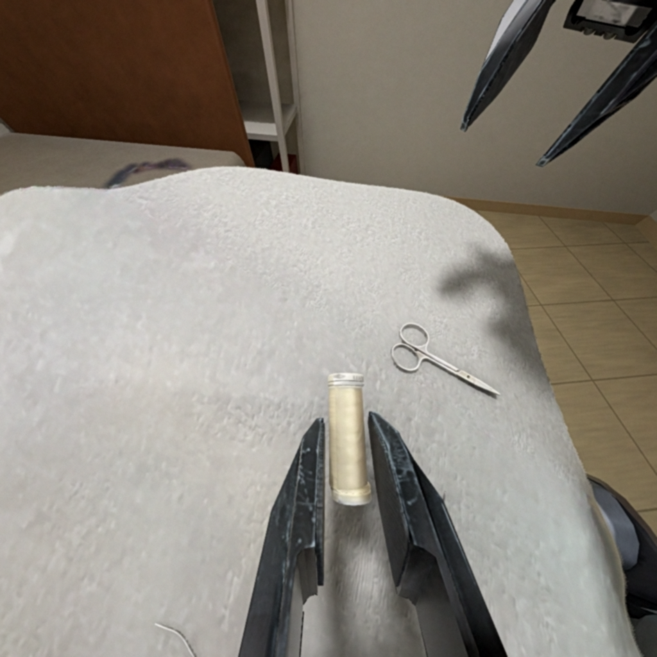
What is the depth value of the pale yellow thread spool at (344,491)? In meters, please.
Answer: 0.080
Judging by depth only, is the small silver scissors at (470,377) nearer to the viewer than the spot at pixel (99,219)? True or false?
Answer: True.
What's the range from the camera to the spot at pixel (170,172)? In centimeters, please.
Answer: 76.5
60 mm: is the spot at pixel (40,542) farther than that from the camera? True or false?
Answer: True.
